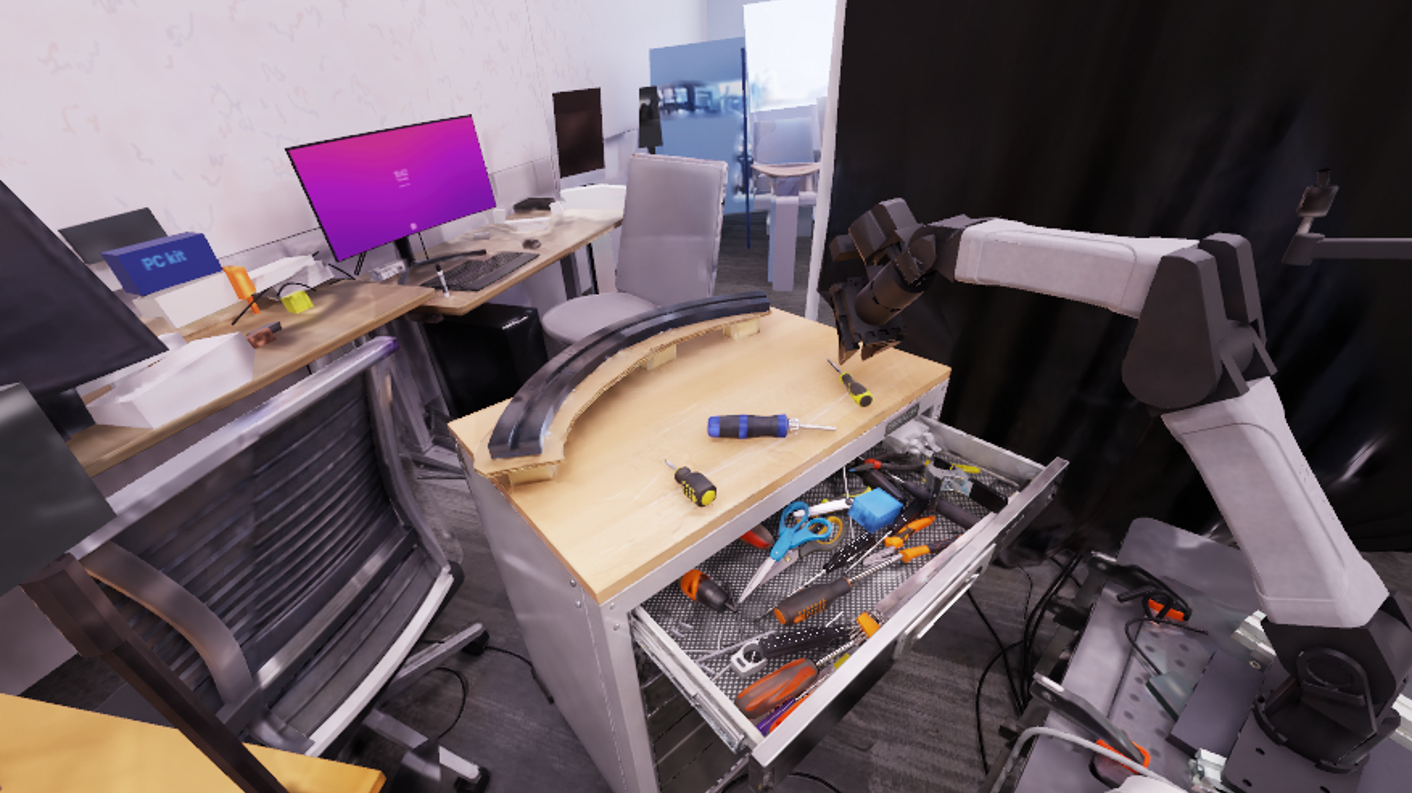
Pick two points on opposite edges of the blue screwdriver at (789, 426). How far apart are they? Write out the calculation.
Physical span ~ 18.3 cm
Edge pixels: (707, 426), (835, 426)
Span in pixels = 835 - 707 = 128 px
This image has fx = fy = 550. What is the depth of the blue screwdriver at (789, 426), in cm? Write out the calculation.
Depth = focal length * physical span / span in pixels = 550 * 18.3 / 128 = 78.6 cm
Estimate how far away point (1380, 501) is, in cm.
144.5
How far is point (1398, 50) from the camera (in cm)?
97.1
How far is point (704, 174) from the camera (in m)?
1.872
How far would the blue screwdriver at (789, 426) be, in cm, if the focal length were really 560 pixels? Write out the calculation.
Depth = focal length * physical span / span in pixels = 560 * 18.3 / 128 = 80.1 cm
